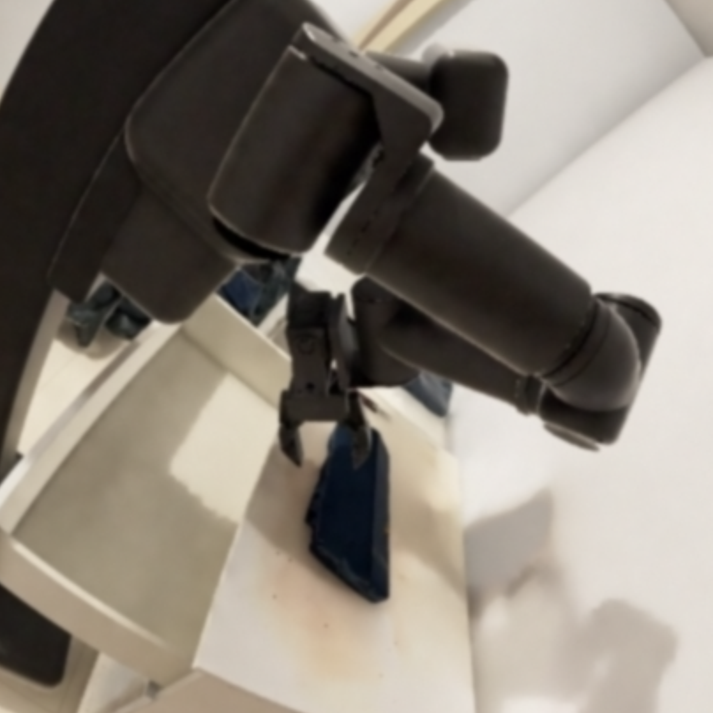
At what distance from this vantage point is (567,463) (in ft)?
2.83

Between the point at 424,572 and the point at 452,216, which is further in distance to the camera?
the point at 424,572

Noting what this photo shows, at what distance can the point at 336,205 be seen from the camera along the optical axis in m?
0.32

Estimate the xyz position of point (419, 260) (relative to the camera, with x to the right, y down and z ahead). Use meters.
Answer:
(0.036, -0.058, 0.293)

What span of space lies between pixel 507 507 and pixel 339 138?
839mm

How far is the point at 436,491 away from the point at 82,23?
984 millimetres

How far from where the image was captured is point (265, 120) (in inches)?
10.69

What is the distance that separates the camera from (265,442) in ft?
3.39

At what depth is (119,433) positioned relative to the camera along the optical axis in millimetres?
789

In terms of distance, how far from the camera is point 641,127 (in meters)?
1.72

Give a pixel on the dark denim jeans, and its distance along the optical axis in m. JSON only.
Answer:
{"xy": [357, 528], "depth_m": 0.681}

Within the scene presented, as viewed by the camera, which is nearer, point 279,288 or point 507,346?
point 507,346

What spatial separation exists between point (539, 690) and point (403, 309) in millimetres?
575

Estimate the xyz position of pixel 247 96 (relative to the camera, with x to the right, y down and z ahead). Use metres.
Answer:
(-0.102, -0.215, 0.377)

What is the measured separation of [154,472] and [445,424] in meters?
0.84

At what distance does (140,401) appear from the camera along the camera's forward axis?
86.7 centimetres

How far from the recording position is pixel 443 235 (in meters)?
0.29

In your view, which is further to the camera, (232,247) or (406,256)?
(232,247)
